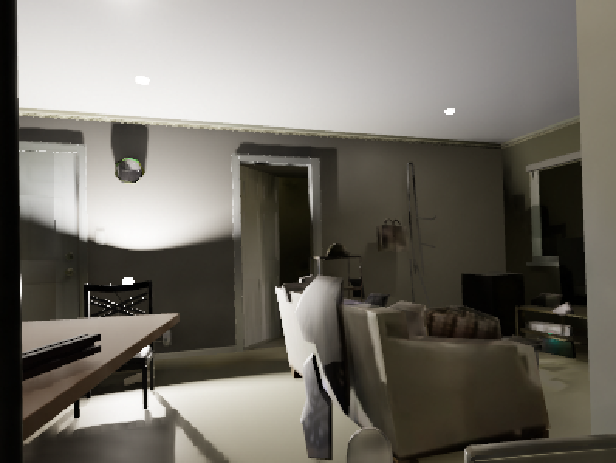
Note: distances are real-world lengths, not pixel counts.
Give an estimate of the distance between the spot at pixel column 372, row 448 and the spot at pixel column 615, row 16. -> about 114.6 centimeters
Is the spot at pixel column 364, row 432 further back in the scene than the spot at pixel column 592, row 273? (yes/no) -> no
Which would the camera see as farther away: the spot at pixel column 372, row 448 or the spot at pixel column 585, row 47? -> the spot at pixel column 585, row 47
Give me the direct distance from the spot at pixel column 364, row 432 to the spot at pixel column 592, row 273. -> about 104.7 centimeters
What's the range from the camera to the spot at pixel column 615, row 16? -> about 93.0 centimeters
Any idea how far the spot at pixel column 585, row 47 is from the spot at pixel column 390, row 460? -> about 117.4 centimeters
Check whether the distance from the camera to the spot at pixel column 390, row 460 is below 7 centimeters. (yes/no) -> no
